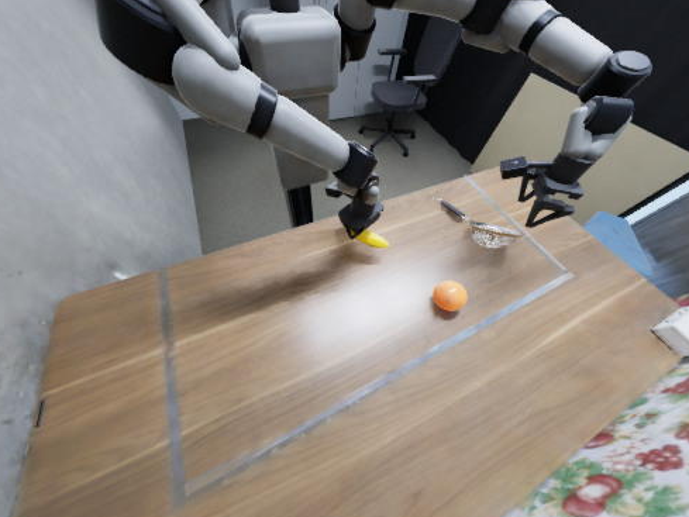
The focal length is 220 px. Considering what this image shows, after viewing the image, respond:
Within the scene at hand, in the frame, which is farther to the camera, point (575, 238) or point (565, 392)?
point (575, 238)

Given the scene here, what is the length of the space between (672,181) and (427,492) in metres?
2.034

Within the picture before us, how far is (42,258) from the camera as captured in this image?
1.728 ft

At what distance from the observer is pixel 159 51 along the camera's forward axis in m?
0.228

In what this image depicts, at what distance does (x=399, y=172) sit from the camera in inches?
87.40

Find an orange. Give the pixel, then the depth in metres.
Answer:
(448, 293), 0.528 metres

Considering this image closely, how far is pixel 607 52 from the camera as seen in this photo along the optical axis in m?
0.372

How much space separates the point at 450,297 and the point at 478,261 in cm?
22.1

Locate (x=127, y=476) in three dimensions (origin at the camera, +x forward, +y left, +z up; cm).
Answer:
(38.5, 37.2, -37.4)

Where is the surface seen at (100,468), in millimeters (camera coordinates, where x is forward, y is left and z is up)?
(388, 421, -363)

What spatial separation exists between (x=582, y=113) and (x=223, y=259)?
815 mm

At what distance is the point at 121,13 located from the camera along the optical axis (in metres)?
0.202

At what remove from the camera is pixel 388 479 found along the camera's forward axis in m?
0.406

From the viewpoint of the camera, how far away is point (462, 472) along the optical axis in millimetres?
418

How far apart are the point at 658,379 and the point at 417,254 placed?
604 millimetres

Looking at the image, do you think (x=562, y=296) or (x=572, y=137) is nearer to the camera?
(x=572, y=137)

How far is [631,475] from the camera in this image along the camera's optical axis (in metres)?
0.350

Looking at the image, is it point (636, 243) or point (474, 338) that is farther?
point (636, 243)
